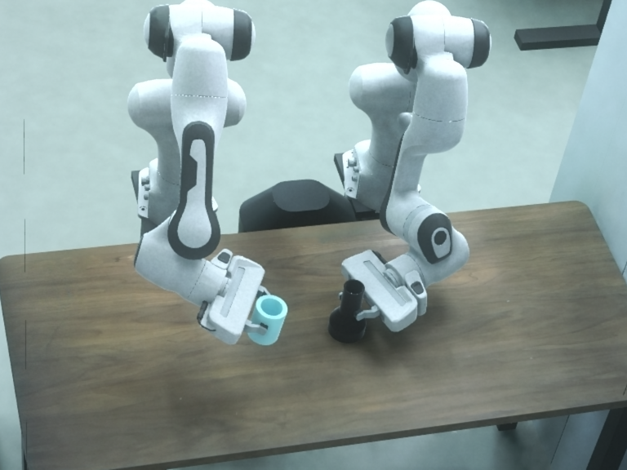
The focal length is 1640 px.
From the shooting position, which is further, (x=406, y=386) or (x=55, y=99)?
(x=55, y=99)

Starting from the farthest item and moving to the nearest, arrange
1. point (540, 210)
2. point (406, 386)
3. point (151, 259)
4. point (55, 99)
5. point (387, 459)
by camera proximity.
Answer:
point (55, 99), point (387, 459), point (540, 210), point (406, 386), point (151, 259)

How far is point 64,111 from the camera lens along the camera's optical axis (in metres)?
4.960

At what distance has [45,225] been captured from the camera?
4624 millimetres

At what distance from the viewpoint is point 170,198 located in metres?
3.708

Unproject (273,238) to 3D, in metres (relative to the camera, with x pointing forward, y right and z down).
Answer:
(3.649, -0.090, 0.008)

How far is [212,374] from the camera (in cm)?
336.1

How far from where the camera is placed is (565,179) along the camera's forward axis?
398.0 cm

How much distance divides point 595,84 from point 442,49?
1.899ft

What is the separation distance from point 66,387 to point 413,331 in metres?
0.746

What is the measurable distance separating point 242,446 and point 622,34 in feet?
4.079

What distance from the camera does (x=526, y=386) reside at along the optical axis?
135.37 inches

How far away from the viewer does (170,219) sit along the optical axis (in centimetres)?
322.3

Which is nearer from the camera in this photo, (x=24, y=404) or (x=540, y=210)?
(x=24, y=404)

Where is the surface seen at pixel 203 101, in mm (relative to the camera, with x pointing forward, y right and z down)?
(3151, -211, -256)

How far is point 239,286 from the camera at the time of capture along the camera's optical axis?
3.247m

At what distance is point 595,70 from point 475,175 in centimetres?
125.1

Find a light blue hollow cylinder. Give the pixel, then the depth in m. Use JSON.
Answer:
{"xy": [268, 304], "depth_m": 3.263}
